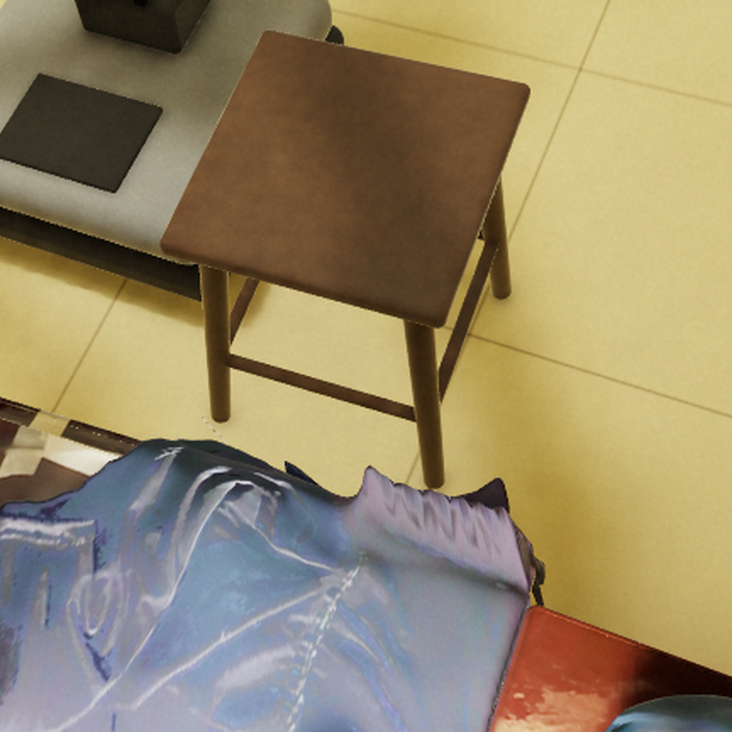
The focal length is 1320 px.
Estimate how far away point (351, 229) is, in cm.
138.7
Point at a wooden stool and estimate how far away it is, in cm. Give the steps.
Pixel: (339, 146)
Endpoints: (298, 387), (400, 57)
Apparent span = √((400 − 298)² + (387 − 57)²) = 345 px
Real span ≈ 41.2 cm
Depth = focal length × real span / apparent span = 1320 × 41.2 / 345 = 157.6 cm
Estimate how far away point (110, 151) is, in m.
1.764
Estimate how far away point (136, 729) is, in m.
0.807
